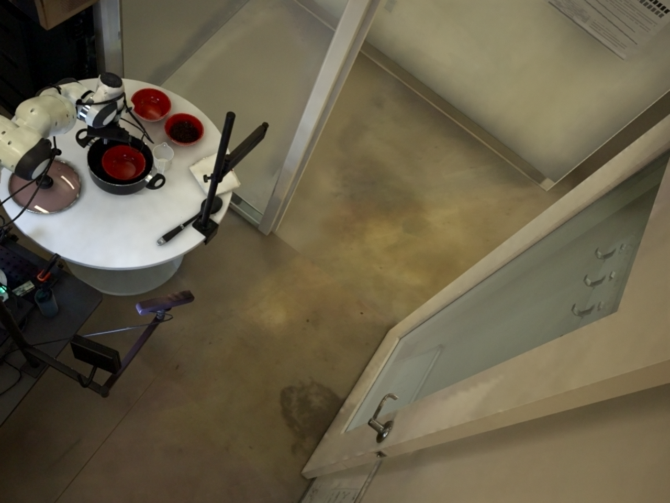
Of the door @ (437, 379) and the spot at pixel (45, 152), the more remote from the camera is the door @ (437, 379).
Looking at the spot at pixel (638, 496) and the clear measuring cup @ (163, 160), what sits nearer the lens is the spot at pixel (638, 496).
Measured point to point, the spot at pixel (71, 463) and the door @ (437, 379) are five feet apart.
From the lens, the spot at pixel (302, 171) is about nine feet away.
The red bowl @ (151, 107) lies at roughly eight feet from the camera.
